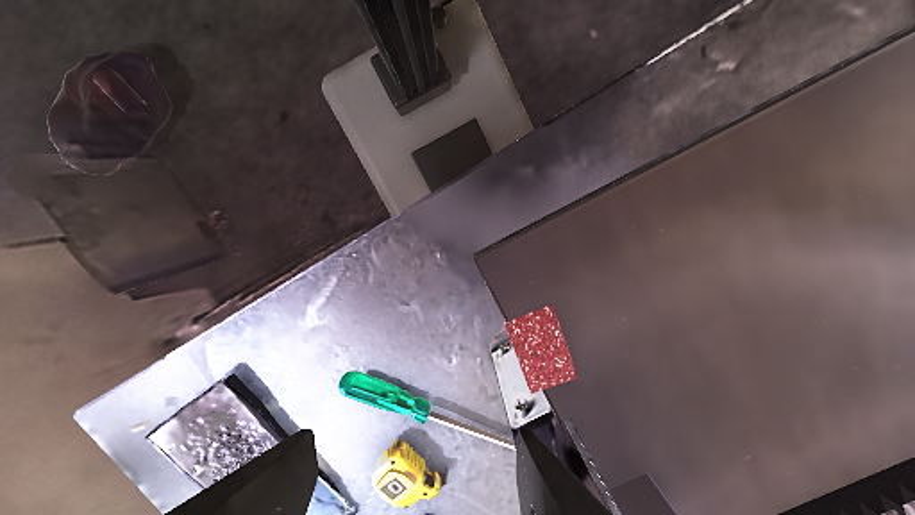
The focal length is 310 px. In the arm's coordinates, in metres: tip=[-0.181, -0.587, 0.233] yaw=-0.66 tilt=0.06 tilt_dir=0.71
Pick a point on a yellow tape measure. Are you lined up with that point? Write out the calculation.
Yellow tape measure: pixel (411, 480)
Where the gripper would land: (444, 266)
Offset right in the image: about -0.034 m
Offset up in the image: about -0.211 m
Image right, in the arm's axes = (cos(yaw), sin(yaw)) = (cos(-0.66), sin(-0.66)) = (0.790, -0.613)
Image up, in the arm's axes = (-sin(yaw), cos(yaw)) = (0.613, 0.790)
Move = offset right * image right + offset up * image up = -0.034 * (0.790, -0.613) + (-0.211) * (0.613, 0.790) = (-0.156, -0.146) m
New position = tip + move = (-0.181, -0.587) + (-0.156, -0.146) = (-0.337, -0.733) m
Length of the move = sqrt((-0.156)^2 + (-0.146)^2) = 0.214 m
Lined up (within 0.02 m)? 0.214 >= 0.02, so no
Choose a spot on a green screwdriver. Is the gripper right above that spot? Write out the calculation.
Green screwdriver: pixel (361, 392)
Where the gripper would land: (444, 266)
Offset right in the image: about -0.079 m
Offset up in the image: about -0.116 m
Image right, in the arm's axes = (cos(yaw), sin(yaw)) = (cos(-0.66), sin(-0.66)) = (0.790, -0.613)
Image up, in the arm's axes = (-sin(yaw), cos(yaw)) = (0.613, 0.790)
Move = offset right * image right + offset up * image up = -0.079 * (0.790, -0.613) + (-0.116) * (0.613, 0.790) = (-0.134, -0.043) m
New position = tip + move = (-0.181, -0.587) + (-0.134, -0.043) = (-0.315, -0.630) m
Length of the move = sqrt((-0.134)^2 + (-0.043)^2) = 0.141 m
Lined up (within 0.02 m)? 0.141 >= 0.02, so no
